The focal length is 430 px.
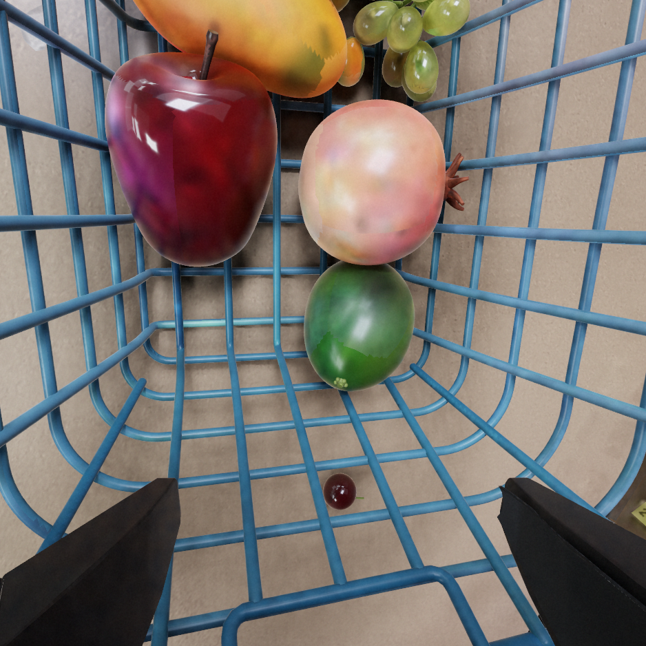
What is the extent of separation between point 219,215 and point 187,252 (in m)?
0.025

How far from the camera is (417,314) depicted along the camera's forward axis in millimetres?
288

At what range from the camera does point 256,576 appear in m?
0.140

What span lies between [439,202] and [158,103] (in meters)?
0.121

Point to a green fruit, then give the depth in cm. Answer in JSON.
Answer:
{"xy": [348, 344], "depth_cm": 20.1}

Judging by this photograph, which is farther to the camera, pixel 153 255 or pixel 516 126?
pixel 516 126

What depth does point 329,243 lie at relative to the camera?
203 mm

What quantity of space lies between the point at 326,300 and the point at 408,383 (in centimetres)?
11.6

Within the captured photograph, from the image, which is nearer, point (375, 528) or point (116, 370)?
point (116, 370)

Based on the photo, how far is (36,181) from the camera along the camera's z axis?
0.215 m

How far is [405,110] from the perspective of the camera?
18.8cm

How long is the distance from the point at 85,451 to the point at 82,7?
233 mm

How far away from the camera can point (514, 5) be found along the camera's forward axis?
0.180m

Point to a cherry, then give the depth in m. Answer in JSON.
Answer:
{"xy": [334, 490], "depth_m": 0.282}

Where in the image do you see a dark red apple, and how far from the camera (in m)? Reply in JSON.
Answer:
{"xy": [169, 122], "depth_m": 0.153}

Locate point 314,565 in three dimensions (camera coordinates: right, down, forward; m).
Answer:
(-0.006, 0.177, 0.316)

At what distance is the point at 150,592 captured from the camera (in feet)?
0.242

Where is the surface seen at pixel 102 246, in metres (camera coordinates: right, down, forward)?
(-0.118, -0.041, 0.230)

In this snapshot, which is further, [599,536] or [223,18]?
[223,18]

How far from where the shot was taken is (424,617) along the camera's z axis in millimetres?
357

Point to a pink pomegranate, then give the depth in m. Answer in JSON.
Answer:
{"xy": [394, 200], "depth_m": 0.183}
